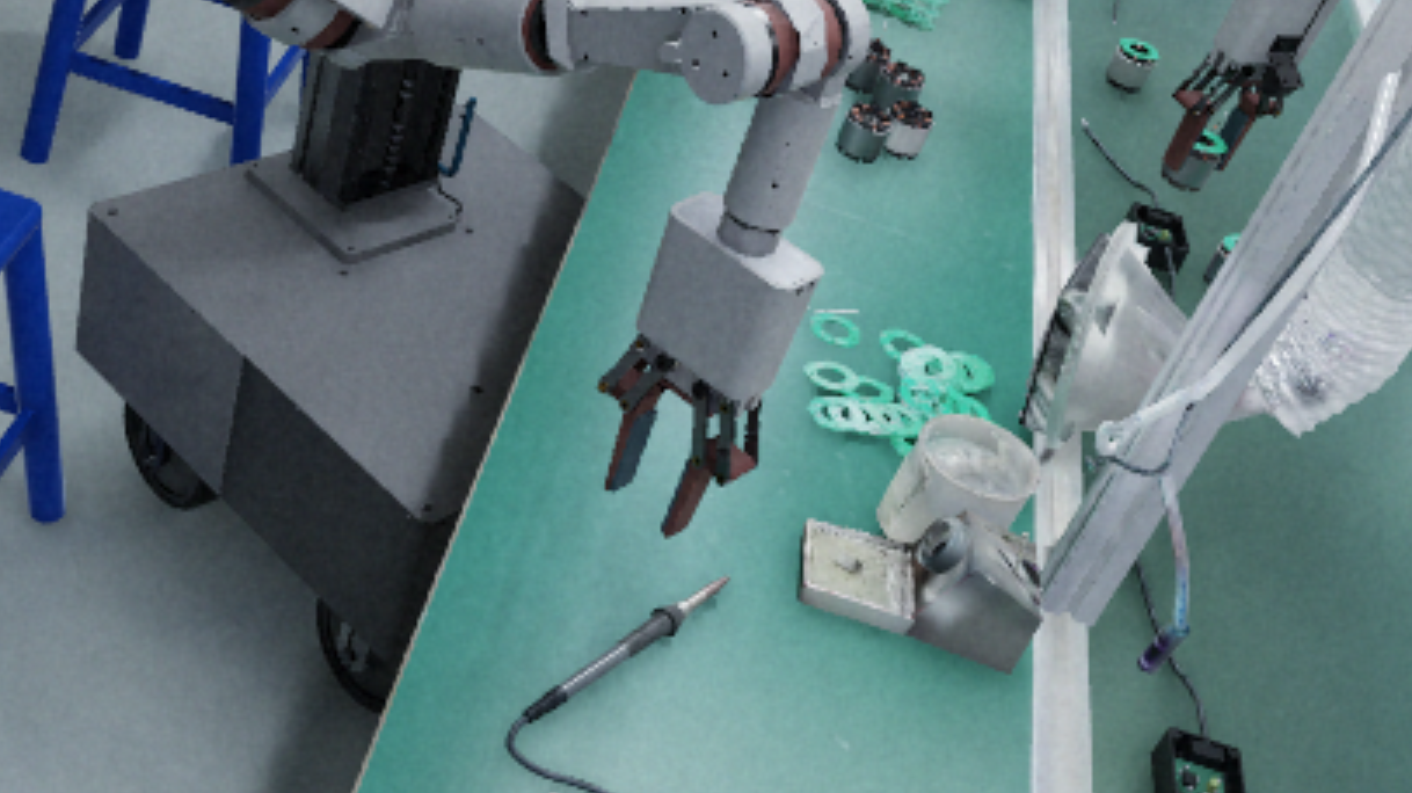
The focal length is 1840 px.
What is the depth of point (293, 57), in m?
2.755
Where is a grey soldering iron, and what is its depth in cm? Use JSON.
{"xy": [666, 624], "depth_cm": 118.0}
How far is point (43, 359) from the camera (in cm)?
199.3
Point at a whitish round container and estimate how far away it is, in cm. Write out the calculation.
Location: (992, 488)
Endpoints: (904, 459), (1014, 521)
Apparent span = sqrt((1014 - 904)^2 + (521 - 459)^2) = 126 px
Physical span: about 8.6 cm
Distance from the camera = focal length * physical span / apparent span = 1840 * 8.6 / 126 = 125.6 cm
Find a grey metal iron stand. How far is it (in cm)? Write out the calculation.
Location: (961, 606)
Endpoints: (911, 564), (1043, 613)
Apparent span = sqrt((1043 - 911)^2 + (613 - 564)^2) = 141 px
Physical span: about 9.7 cm
Distance from the camera = focal length * physical span / apparent span = 1840 * 9.7 / 141 = 126.6 cm
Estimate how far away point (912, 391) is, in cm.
146.8
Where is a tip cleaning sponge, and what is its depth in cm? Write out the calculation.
Location: (846, 554)
Endpoints: (810, 553), (907, 583)
Apparent span = sqrt((907 - 810)^2 + (583 - 553)^2) = 102 px
Physical span: about 7.0 cm
Distance from the camera = focal length * physical span / apparent span = 1840 * 7.0 / 102 = 126.3 cm
